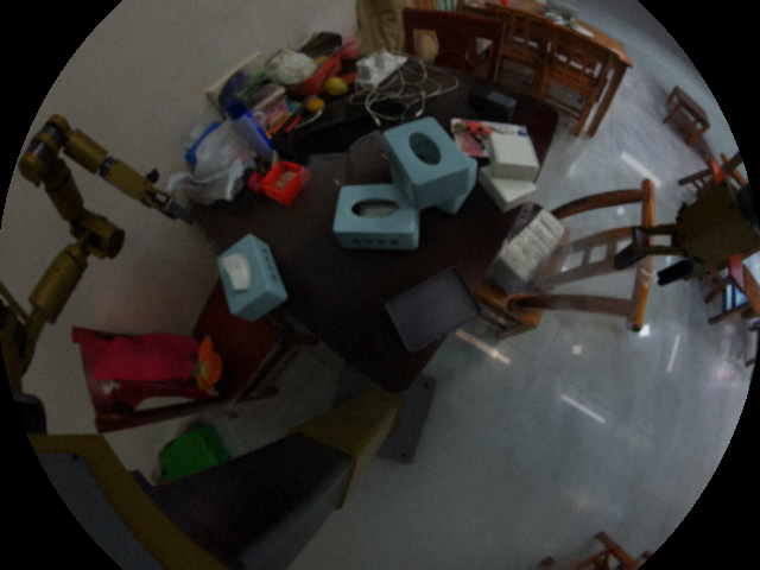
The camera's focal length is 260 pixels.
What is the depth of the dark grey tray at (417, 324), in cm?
48.6
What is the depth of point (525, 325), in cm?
79.0
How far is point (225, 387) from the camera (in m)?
0.91
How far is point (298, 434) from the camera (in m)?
0.47
